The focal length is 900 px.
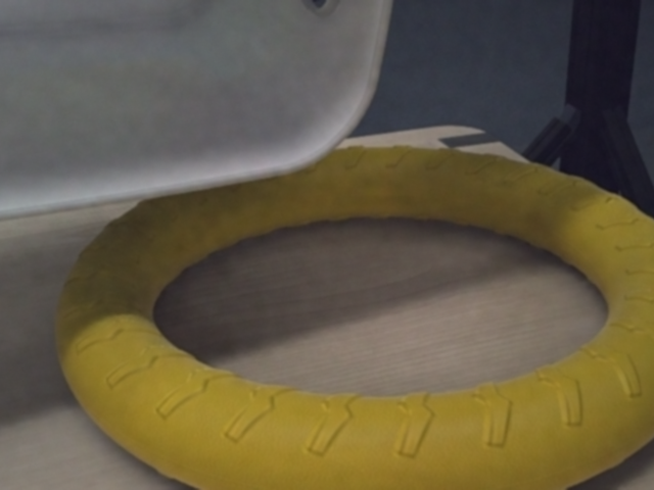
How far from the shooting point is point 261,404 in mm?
294

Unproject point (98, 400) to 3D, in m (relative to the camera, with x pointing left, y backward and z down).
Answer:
(0.082, -0.324, 0.056)

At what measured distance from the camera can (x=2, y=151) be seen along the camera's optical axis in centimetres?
33.7

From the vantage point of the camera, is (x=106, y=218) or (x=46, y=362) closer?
(x=46, y=362)

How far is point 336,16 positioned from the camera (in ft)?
1.19

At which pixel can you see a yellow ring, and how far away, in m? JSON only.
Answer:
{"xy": [249, 443], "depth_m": 0.289}

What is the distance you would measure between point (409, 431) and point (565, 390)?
0.183 ft

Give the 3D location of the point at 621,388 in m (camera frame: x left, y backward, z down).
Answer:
(-0.100, -0.302, 0.049)

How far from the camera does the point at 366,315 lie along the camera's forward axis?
1.387ft

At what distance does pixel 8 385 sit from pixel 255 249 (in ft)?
0.51

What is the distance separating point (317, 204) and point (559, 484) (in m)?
0.24

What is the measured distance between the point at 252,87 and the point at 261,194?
95 millimetres

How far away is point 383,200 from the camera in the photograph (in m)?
0.50

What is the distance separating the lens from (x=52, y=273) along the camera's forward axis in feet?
1.55

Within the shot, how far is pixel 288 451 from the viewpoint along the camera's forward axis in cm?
28.5

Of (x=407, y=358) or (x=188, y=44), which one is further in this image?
(x=188, y=44)

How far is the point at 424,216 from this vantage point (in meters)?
0.51

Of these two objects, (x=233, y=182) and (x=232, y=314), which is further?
(x=232, y=314)
